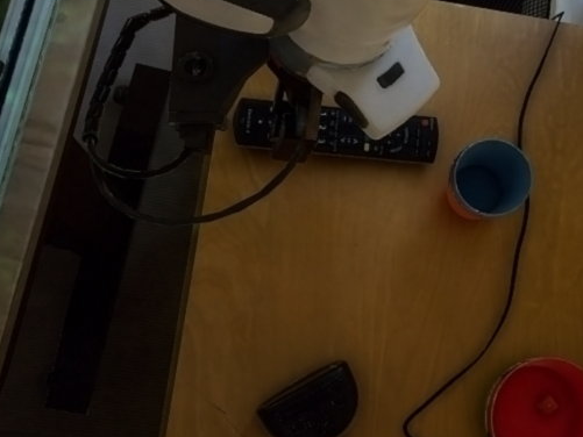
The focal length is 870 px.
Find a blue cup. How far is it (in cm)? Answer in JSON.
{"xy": [509, 179], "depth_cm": 90.5}
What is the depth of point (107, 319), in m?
1.462
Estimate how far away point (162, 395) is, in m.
1.586
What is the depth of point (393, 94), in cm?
59.9
